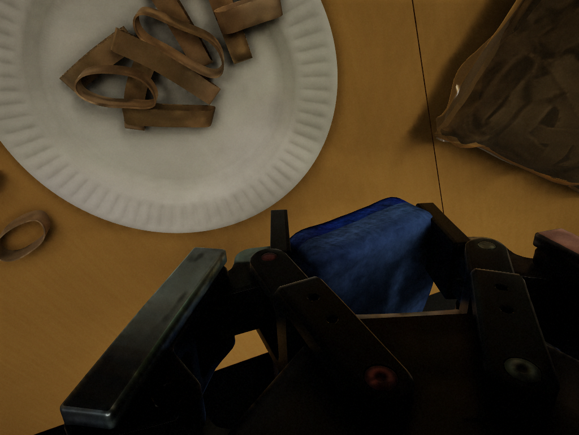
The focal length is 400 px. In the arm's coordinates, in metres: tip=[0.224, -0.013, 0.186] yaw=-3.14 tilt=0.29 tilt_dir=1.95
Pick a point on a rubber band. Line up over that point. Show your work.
Rubber band: pixel (192, 85)
Where the gripper would land: (296, 97)
Gap right in the picture ≈ -0.068 m
Gap up in the picture ≈ 0.016 m
Picture right, in the arm's axes = (cos(yaw), sin(yaw)) = (cos(-3.14), sin(-3.14)) = (-1.000, -0.002)
Picture up, in the arm's axes = (-sin(yaw), cos(yaw)) = (0.002, -1.000)
Move = gap right × picture right + gap up × picture up = -0.068 × (-1.000, -0.002) + 0.016 × (0.002, -1.000) = (0.068, -0.016) m
New position = tip + move = (0.224, -0.013) + (0.068, -0.016) = (0.292, -0.029) m
Length of the move = √(0.068² + (-0.016)²) = 0.070 m
Already lined up (within 0.02 m)? 0.070 ≥ 0.02, so no
